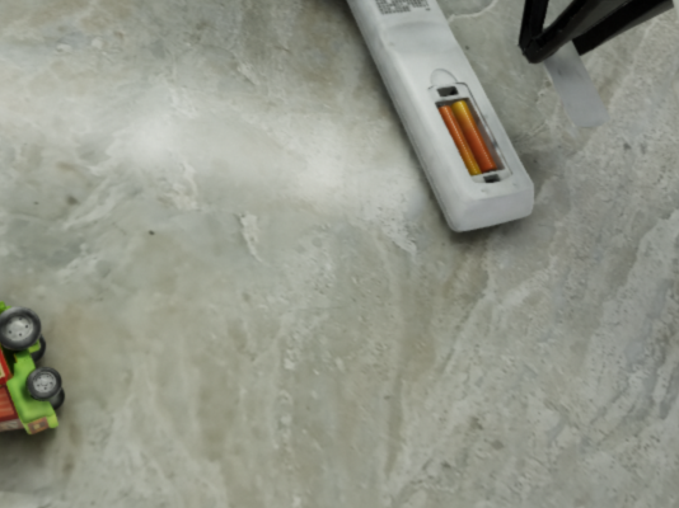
3D dist the orange battery at (476, 145) to the white remote control at (394, 40): 7.3 cm
3D dist point (467, 418) to point (450, 234): 9.6 cm
3D dist point (589, 95) to point (560, 144): 5.4 cm
3D dist point (577, 227) to point (357, 4): 17.1 cm
